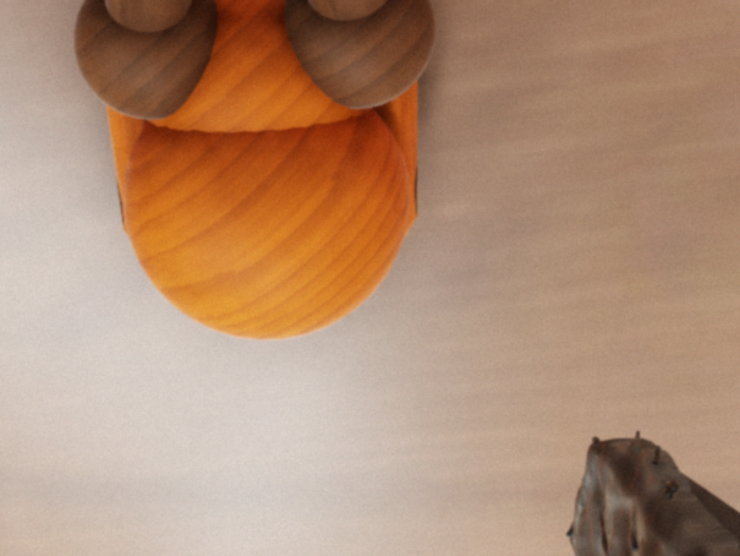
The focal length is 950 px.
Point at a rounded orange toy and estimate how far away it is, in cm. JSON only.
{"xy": [220, 210], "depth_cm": 12.3}
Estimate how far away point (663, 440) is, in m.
0.188
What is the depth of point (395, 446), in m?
0.191
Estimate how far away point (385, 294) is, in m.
0.177
